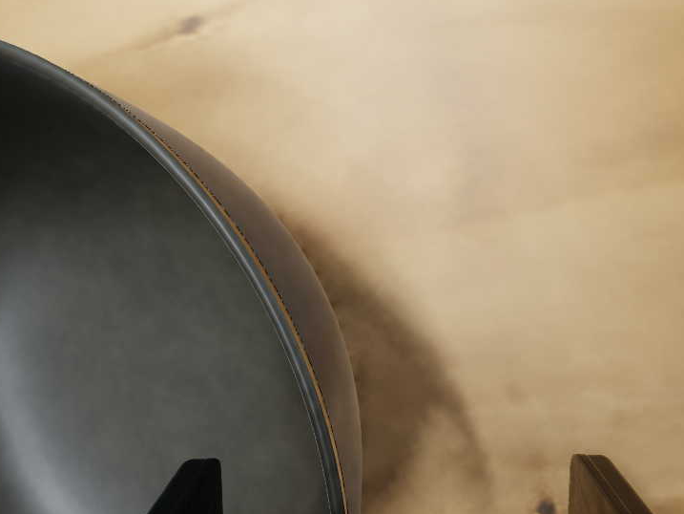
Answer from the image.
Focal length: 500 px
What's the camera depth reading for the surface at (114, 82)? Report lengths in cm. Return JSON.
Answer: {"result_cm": 15.6}
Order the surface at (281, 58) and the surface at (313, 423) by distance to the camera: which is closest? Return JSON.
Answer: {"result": "surface at (313, 423)"}
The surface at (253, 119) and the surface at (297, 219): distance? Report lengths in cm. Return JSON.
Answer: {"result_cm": 3.1}
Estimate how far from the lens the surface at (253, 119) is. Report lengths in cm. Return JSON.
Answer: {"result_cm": 14.3}
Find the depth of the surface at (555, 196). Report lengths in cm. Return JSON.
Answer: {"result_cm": 11.8}
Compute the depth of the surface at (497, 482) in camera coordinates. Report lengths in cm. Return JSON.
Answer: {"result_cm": 13.5}
